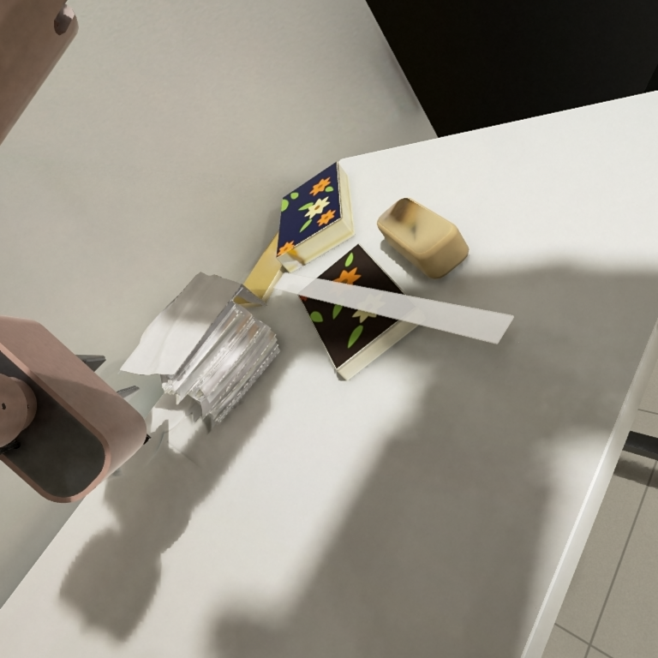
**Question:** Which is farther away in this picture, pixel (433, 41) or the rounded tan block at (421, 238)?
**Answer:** Pixel (433, 41).

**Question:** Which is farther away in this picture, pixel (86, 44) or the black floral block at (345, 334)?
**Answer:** Pixel (86, 44).

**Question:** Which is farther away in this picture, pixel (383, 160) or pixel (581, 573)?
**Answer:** Pixel (581, 573).

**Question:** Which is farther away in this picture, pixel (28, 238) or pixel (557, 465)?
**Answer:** Pixel (28, 238).

